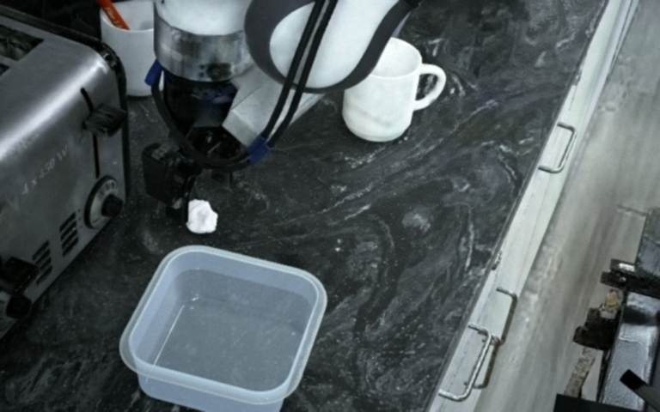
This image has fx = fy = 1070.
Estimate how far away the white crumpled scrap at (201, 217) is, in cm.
107.0
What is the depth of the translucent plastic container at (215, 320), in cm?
89.2
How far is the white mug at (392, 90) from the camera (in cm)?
116.5
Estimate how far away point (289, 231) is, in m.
1.050
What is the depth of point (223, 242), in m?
1.031
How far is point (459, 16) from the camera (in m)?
1.366
